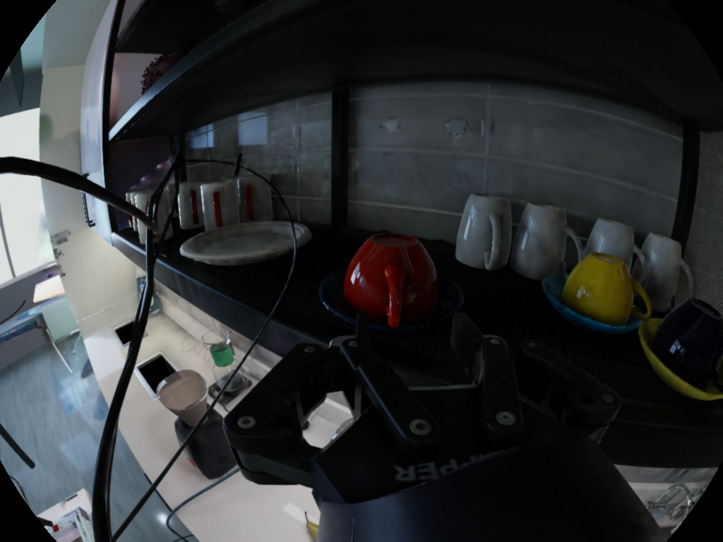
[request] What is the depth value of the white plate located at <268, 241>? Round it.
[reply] About 0.47 m.
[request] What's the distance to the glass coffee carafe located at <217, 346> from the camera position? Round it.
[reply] About 0.83 m.
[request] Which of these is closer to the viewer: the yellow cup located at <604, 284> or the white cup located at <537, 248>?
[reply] The yellow cup.
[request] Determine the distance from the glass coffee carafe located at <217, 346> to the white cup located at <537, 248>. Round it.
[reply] About 0.92 m.
